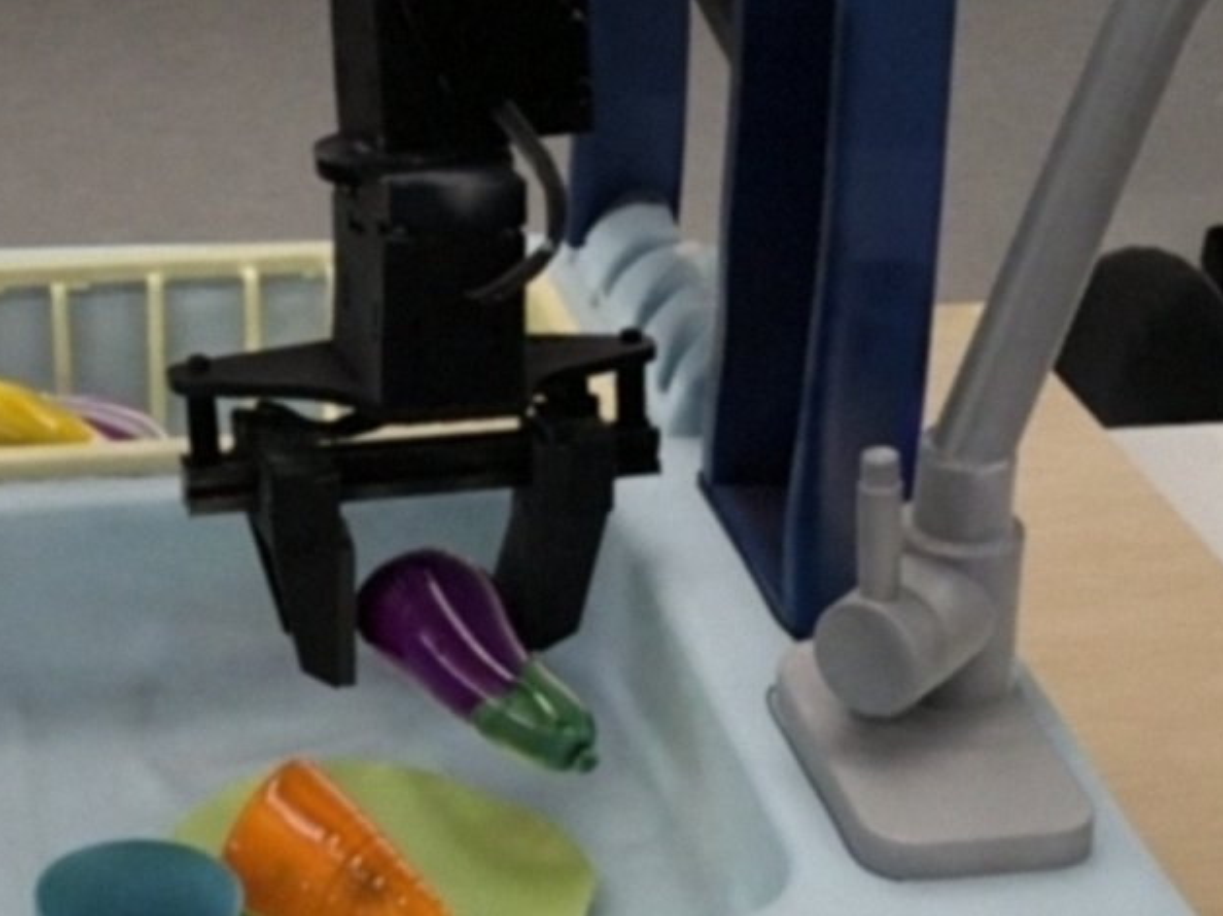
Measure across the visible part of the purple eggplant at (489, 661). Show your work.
True size ≈ 2.3 cm
Endpoints: (448, 711), (518, 628)
Size in pixels = sqrt((518 - 448)^2 + (711 - 628)^2) = 109 px
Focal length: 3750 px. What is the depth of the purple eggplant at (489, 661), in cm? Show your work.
Depth = focal length * true size / size in pixels = 3750 * 2.3 / 109 = 79.1 cm
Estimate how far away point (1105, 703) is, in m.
1.02
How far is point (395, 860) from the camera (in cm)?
73.5
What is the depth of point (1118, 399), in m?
2.71
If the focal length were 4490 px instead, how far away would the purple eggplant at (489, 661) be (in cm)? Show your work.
Depth = focal length * true size / size in pixels = 4490 * 2.3 / 109 = 94.7 cm
